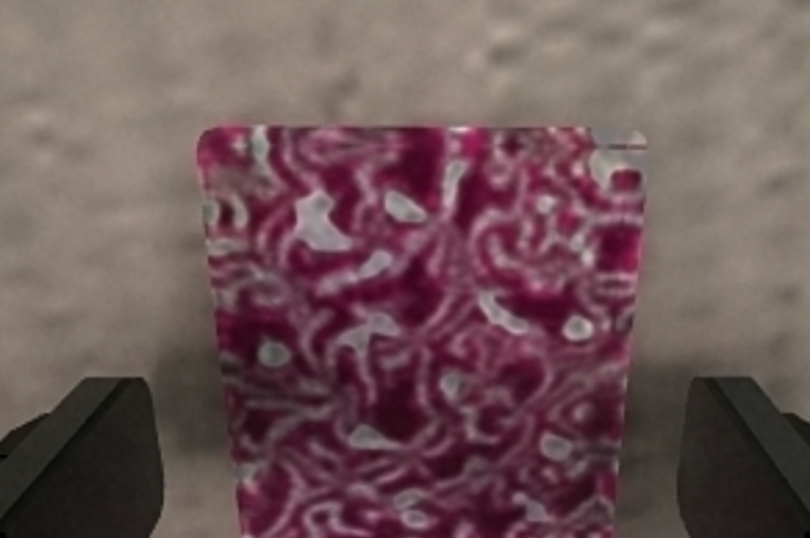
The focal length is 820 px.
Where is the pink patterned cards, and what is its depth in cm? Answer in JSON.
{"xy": [497, 284], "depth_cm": 11.2}
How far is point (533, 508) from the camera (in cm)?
12.7
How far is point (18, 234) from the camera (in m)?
0.111
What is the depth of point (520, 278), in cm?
11.2
